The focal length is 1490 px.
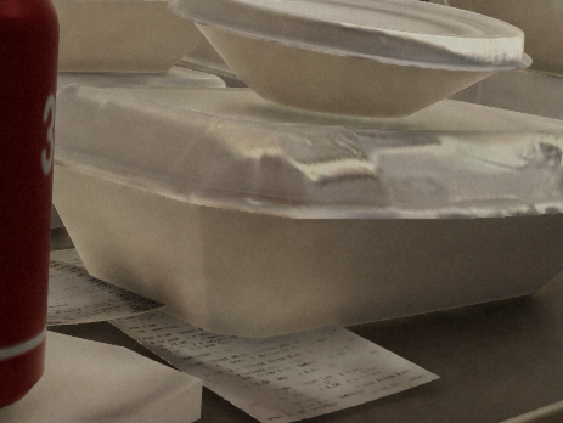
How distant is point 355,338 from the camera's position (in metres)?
0.519

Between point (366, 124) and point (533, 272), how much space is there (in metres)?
0.099

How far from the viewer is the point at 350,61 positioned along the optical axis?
515mm

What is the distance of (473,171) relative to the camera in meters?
0.542

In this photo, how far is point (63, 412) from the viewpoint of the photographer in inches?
16.11

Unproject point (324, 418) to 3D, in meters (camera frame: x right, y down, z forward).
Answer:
(0.012, 0.062, 0.449)

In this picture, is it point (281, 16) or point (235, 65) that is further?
point (235, 65)

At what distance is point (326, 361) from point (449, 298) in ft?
0.292

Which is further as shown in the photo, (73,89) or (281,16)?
(73,89)

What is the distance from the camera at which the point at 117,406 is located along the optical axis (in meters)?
0.413

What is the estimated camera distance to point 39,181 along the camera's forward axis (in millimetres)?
386

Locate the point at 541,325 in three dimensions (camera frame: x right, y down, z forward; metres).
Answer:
(0.097, 0.042, 0.568)

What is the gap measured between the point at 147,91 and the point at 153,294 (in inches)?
3.39

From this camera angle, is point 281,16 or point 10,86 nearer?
point 10,86

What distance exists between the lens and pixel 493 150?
1.823 feet

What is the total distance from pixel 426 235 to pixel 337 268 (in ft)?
0.118

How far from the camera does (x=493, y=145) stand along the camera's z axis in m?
0.557

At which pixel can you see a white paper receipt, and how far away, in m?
(311, 356), 0.499 m
